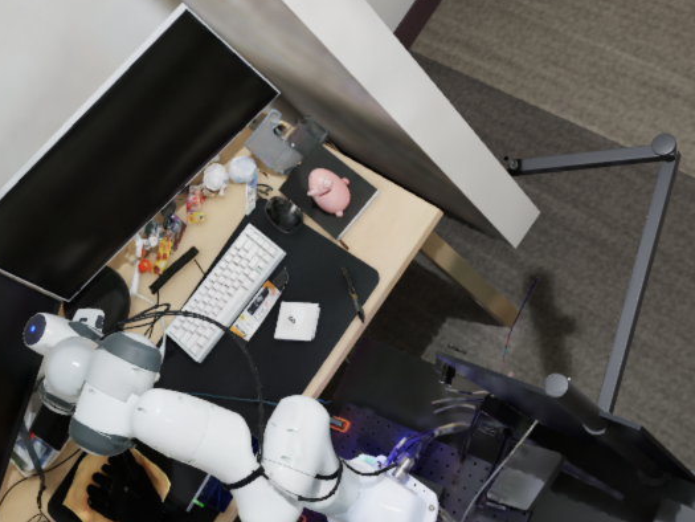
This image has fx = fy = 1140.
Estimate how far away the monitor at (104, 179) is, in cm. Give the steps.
Physical size ~ 70.8 cm
Edge pixels: (11, 275), (232, 48)
Size in the image = sqrt((232 - 11)**2 + (275 - 48)**2) = 317 px
Depth = focal length * physical size / size in the image = 1140 * 70.8 / 317 = 254.6 cm
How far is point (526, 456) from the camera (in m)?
2.147
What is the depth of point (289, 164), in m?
2.637
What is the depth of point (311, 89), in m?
2.813
